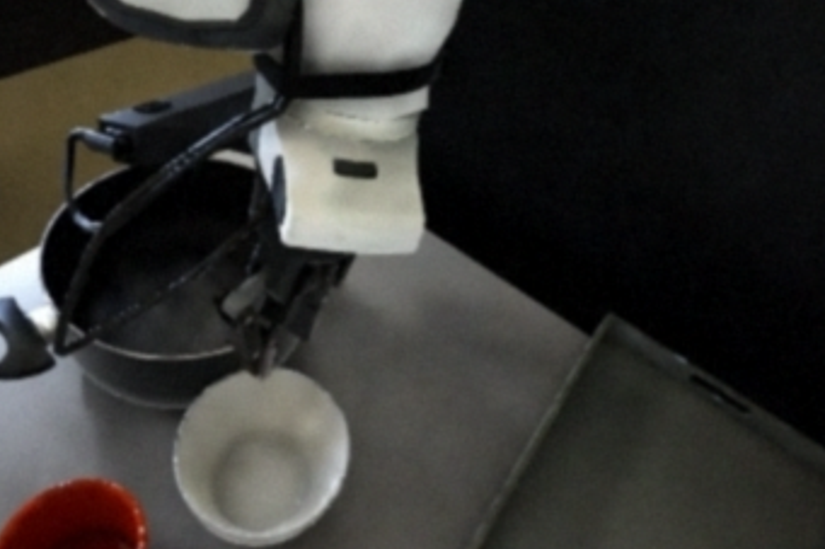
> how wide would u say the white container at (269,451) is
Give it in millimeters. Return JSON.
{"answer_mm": 131}
